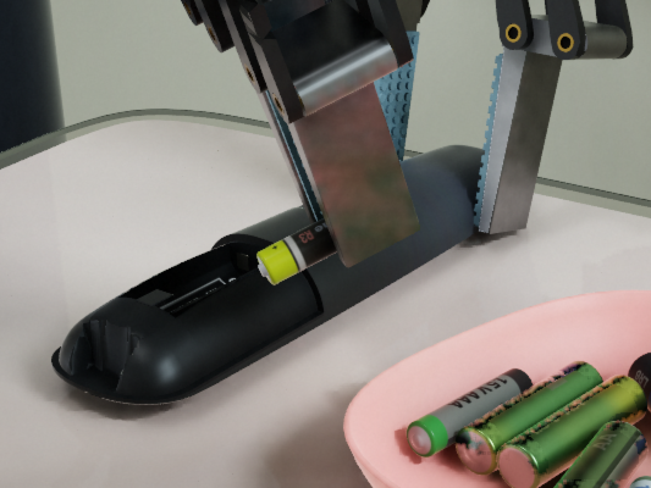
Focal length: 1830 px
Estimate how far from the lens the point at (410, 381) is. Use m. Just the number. 0.500
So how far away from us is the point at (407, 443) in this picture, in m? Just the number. 0.492
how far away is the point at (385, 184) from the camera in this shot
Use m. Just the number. 0.494
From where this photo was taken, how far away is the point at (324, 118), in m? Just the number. 0.475
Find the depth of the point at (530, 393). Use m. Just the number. 0.497
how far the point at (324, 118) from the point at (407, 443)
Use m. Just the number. 0.090
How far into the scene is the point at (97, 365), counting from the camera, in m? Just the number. 0.543
